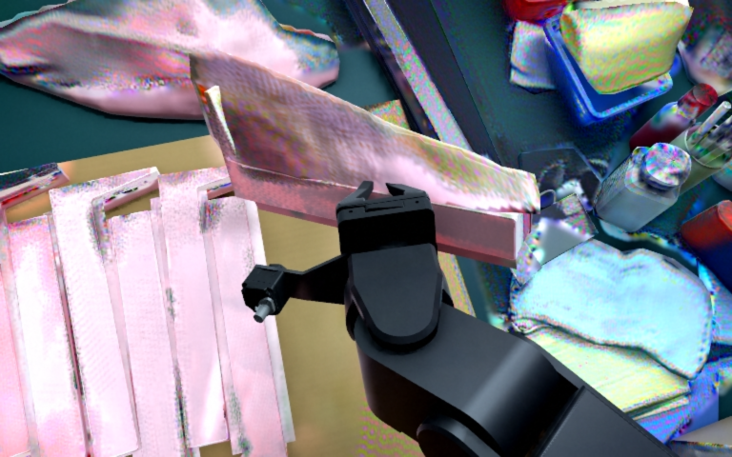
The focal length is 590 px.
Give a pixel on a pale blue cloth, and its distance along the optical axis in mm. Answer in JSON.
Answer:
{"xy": [620, 300], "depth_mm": 732}

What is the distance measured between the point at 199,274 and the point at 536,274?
0.405 meters

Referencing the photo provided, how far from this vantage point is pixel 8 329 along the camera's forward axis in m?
0.555

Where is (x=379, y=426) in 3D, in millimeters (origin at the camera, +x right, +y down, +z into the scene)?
(14, 201, 594)

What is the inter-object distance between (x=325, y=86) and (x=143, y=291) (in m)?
0.390

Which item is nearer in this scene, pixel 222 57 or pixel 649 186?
pixel 222 57

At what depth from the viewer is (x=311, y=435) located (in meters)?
0.587

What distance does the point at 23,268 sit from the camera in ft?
1.887

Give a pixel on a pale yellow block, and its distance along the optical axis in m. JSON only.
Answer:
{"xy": [632, 34], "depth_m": 0.792}

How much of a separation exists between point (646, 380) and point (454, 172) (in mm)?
449

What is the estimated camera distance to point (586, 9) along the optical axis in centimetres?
80.0

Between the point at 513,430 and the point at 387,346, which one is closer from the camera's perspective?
the point at 513,430

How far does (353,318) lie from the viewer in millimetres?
371

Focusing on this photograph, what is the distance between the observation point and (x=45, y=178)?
0.624 meters

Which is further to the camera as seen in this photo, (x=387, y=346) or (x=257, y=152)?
(x=257, y=152)

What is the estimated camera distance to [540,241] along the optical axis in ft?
2.432

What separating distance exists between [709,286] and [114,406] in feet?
2.397

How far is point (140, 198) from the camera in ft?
2.146

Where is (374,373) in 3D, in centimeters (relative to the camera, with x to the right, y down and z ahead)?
(0.5, 8.1, 32.7)
